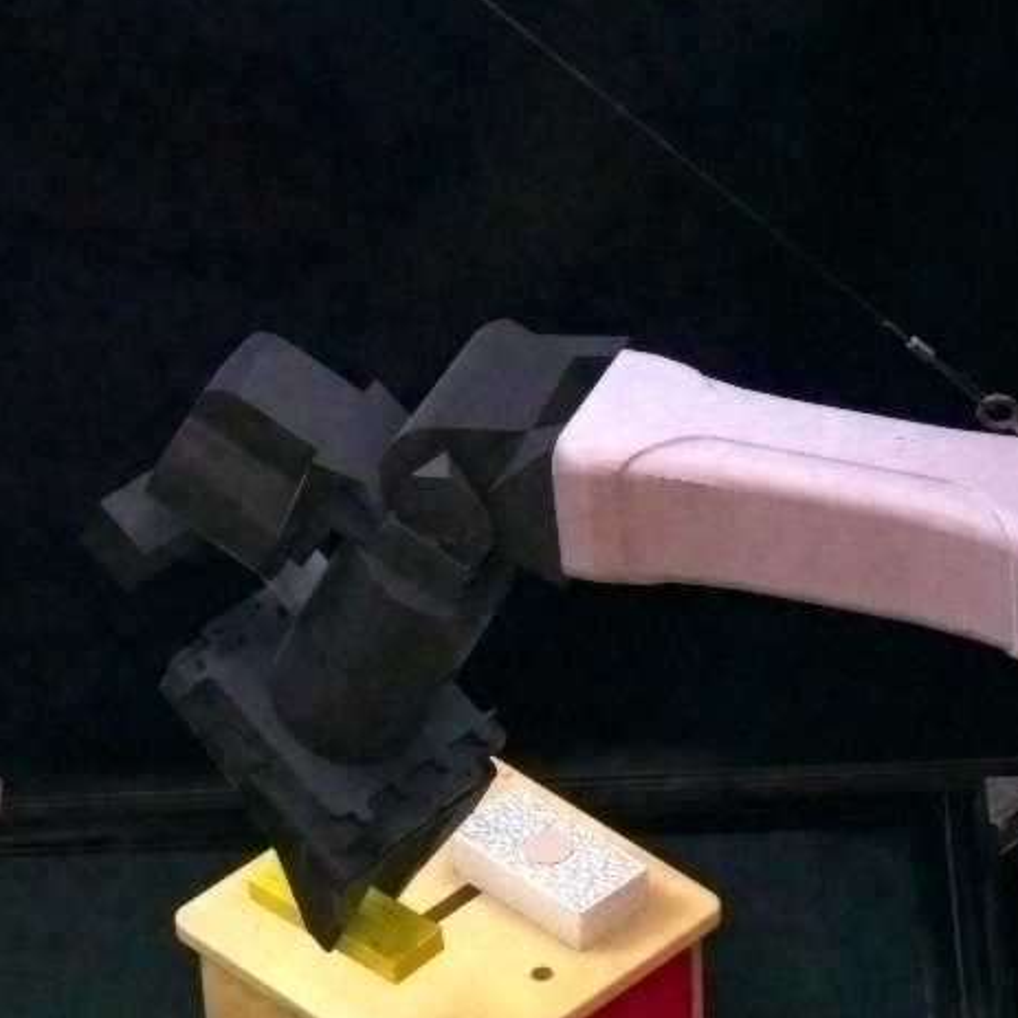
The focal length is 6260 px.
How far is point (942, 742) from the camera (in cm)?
258.4
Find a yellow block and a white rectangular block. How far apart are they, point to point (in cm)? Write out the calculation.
Yellow block: at (394, 953), depth ≈ 223.1 cm
White rectangular block: at (537, 847), depth ≈ 236.6 cm
Offset across the image ≈ 6.0 cm
Depth offset = 236.6 − 223.1 = 13.5 cm
Distance = √(offset across the image² + depth offset²) = √(6.0² + 13.5²) = 14.8 cm
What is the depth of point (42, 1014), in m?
2.499
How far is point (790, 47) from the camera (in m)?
2.359
